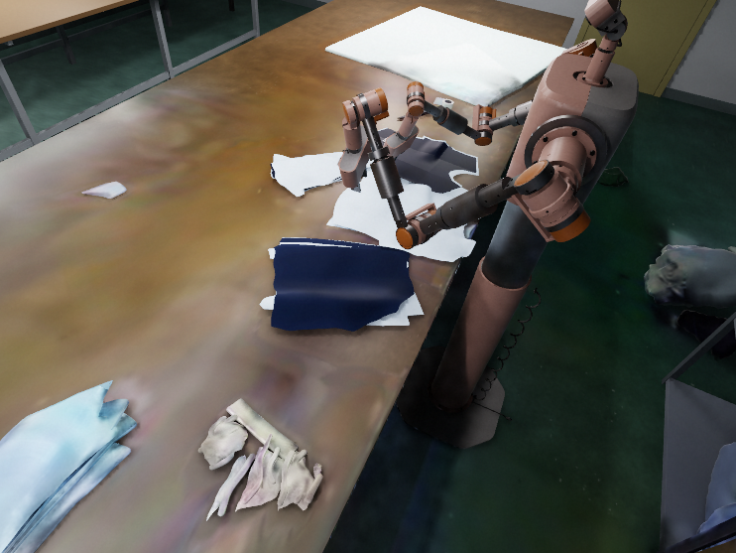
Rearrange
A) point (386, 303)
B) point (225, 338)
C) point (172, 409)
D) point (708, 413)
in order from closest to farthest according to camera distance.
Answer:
1. point (172, 409)
2. point (225, 338)
3. point (386, 303)
4. point (708, 413)

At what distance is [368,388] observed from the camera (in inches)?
42.94

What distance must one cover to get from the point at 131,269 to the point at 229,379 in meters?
0.494

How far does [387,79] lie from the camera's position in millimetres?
2411

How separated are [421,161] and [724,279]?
1.790m

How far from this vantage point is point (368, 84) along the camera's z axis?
7.690ft

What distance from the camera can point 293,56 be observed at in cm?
250.9

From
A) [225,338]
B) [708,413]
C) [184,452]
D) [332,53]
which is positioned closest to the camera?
[184,452]

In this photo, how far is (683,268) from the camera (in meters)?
2.467

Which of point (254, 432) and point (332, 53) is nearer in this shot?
point (254, 432)

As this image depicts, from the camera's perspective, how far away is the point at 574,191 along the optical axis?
0.883 m

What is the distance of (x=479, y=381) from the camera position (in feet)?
6.927

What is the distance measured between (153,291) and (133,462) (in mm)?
491

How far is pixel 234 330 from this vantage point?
117.4cm

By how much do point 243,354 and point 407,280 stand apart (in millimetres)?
529

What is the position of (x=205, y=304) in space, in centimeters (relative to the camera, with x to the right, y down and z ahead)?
(-45.0, 7.9, 122.6)

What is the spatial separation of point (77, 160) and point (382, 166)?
124.0 cm

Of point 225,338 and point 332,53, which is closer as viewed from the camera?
point 225,338

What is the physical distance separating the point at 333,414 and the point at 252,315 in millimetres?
370

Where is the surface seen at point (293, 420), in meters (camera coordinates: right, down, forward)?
(-0.174, 0.333, 1.011)

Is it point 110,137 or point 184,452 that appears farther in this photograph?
point 110,137

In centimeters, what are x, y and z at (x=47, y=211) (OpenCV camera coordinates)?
(-102.7, -20.4, 142.5)

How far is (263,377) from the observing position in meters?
1.082
